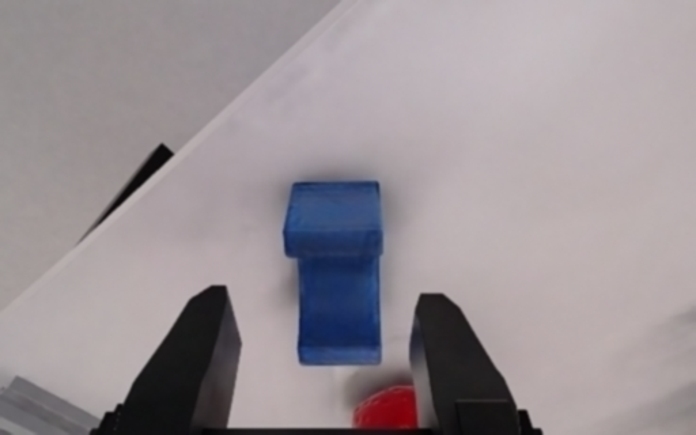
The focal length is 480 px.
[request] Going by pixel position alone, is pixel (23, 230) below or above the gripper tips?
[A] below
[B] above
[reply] B
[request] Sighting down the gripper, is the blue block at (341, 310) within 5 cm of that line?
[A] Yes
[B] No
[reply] A
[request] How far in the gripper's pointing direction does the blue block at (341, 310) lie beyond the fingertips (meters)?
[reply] 0.025 m
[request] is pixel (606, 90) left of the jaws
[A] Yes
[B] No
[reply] B
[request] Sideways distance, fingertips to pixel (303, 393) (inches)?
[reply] left 0.6 in
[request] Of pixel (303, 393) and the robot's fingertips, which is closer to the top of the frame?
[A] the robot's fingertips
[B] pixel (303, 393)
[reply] A
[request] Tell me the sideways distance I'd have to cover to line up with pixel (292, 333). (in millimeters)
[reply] left 17 mm
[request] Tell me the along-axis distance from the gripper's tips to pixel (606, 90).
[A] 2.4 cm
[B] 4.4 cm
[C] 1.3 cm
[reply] B
